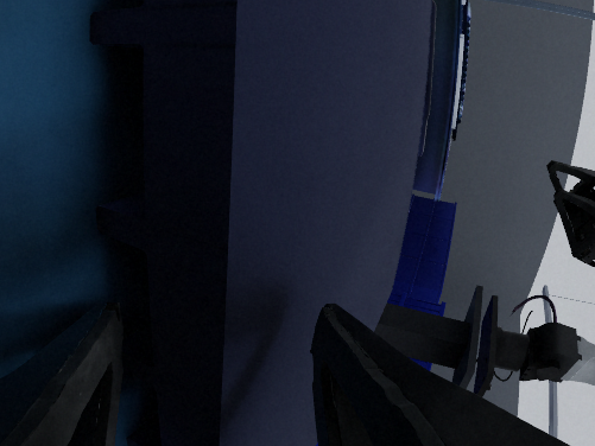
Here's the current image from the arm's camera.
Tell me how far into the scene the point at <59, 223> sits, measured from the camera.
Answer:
around 7.2 centimeters
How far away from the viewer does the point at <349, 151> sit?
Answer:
around 13.0 centimeters
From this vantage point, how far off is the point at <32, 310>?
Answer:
around 6.9 centimeters
